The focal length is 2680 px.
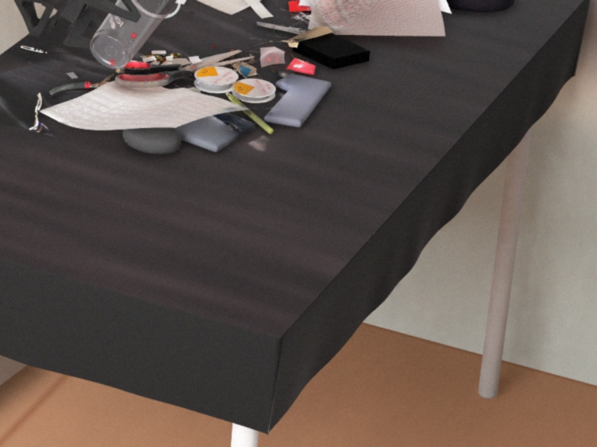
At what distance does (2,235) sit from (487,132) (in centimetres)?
83.8

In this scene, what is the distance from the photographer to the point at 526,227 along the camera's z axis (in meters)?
4.62

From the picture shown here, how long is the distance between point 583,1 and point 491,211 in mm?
478

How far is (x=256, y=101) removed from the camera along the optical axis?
389.0cm

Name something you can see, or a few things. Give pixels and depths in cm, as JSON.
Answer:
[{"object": "off-white patterned sheet", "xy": [145, 107], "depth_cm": 379.8}, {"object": "black box", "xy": [330, 52], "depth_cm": 402.0}, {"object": "elastic cord spool", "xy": [219, 81], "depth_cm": 391.0}, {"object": "black handled scissors", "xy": [138, 77], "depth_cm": 389.8}, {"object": "clear plastic cup", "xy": [130, 39], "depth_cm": 369.1}]

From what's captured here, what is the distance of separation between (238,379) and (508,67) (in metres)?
0.91

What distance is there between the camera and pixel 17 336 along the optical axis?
11.409ft

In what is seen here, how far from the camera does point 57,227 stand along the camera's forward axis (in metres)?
3.51

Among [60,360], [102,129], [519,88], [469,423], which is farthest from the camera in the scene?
[469,423]

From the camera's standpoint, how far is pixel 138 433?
4.45m

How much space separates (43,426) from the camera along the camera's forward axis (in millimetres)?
4446

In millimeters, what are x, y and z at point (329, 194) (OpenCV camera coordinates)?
(43, -40, 3655)

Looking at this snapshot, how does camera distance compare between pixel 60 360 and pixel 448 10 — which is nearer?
pixel 60 360

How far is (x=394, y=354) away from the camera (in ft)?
15.54

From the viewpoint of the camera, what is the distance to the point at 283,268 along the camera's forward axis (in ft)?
11.36

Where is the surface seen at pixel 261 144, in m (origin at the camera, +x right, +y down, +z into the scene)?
(-0.052, -0.111, 3.772)

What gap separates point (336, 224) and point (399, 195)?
13.0 cm

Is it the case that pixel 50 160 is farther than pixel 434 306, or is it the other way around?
pixel 434 306
